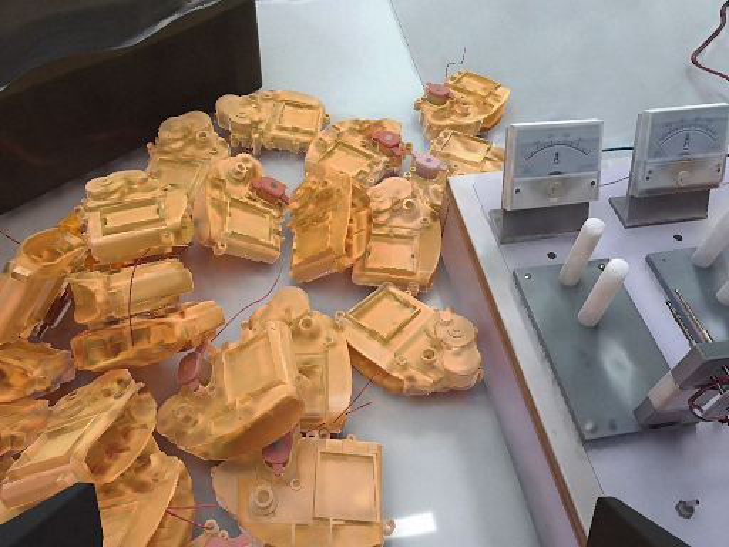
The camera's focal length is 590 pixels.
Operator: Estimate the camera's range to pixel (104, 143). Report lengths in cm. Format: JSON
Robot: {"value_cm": 52.7}
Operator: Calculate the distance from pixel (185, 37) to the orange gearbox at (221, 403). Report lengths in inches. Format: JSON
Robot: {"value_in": 13.4}
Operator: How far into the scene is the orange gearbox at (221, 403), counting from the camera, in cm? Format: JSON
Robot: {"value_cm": 35.2}
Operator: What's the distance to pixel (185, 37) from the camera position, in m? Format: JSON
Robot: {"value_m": 0.521}
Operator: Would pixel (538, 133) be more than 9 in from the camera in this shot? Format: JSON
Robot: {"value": true}
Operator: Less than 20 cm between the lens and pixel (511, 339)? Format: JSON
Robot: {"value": false}
